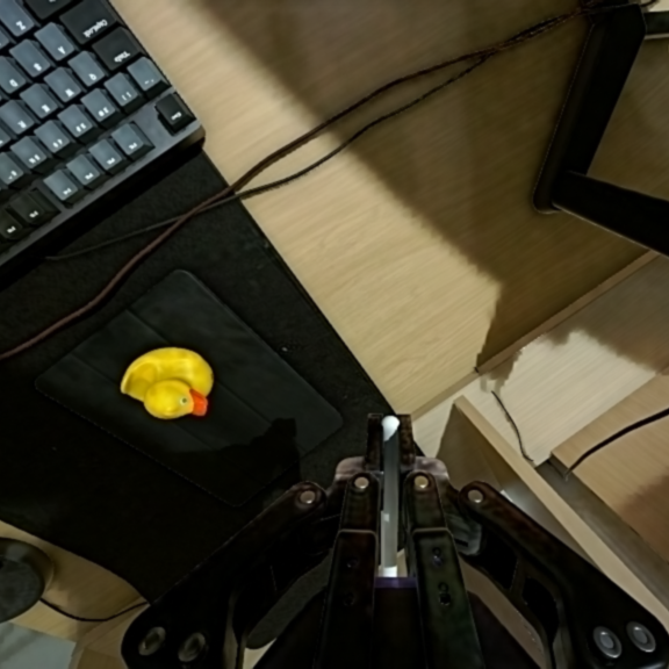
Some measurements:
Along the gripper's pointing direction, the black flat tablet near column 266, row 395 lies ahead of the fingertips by 18cm.
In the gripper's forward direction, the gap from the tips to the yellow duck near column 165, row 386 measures 11cm.
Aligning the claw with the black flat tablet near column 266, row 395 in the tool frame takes 14cm to the left and 10cm down.
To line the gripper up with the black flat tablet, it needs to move 14cm to the left.
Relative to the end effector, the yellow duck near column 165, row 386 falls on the left.
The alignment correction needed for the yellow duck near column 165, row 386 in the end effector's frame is 19cm to the left and 5cm down.
